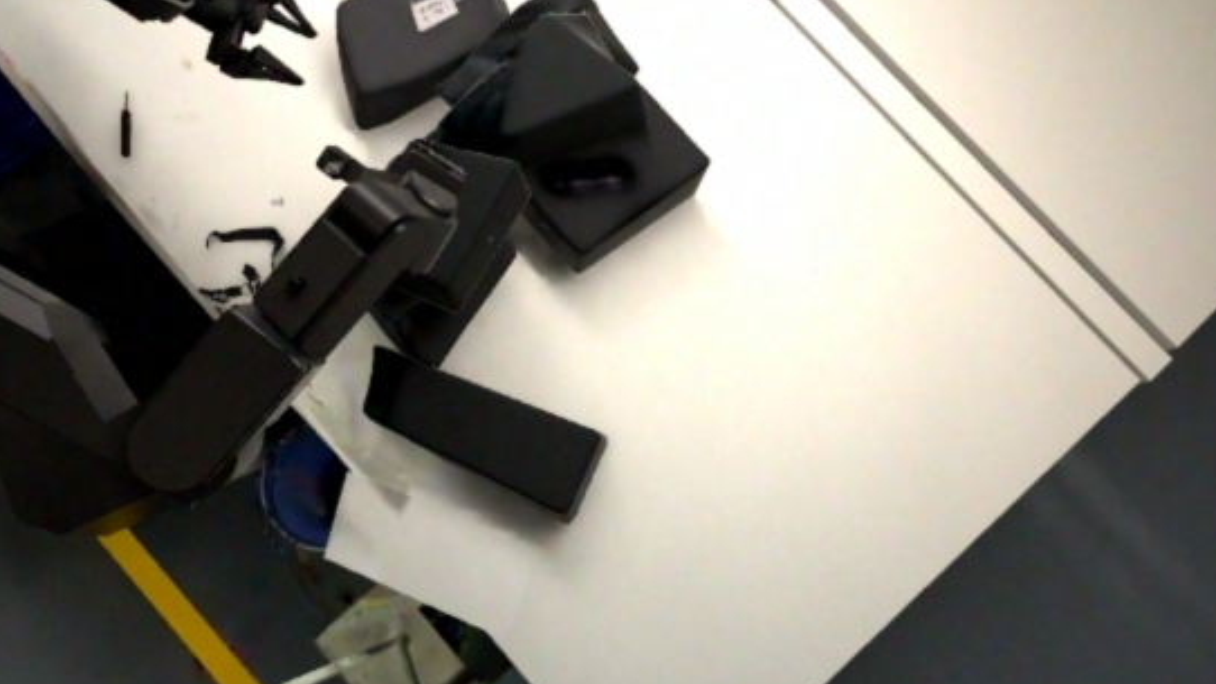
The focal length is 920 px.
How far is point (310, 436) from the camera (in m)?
1.819
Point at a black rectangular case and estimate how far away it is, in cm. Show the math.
Pixel: (467, 413)
Edge pixels: (368, 385), (591, 482)
Size in pixels = √((591 - 368)² + (482 - 385)²) = 243 px
Physical size ≈ 32.8 cm
Distance = focal length · physical size / size in pixels = 920 · 32.8 / 243 = 124.2 cm
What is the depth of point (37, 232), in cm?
187.5
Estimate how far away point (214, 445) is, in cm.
78.3
